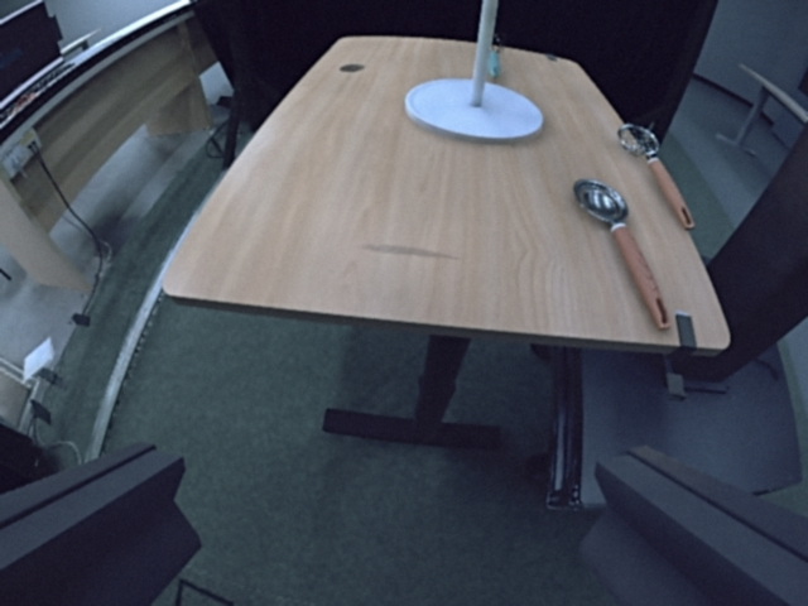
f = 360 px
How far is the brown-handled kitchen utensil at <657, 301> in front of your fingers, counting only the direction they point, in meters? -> 0.219 m
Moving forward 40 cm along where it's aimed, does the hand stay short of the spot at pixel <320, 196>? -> No
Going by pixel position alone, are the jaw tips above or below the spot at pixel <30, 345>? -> Below
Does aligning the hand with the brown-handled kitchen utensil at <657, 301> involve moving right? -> Yes
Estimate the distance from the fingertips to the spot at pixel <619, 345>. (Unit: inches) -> 11.4 in
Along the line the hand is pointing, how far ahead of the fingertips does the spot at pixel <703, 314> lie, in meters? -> 0.226 m
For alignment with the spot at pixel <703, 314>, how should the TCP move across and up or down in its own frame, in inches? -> Right: 12.6 in; up: 1.3 in
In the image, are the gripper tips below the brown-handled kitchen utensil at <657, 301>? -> Yes
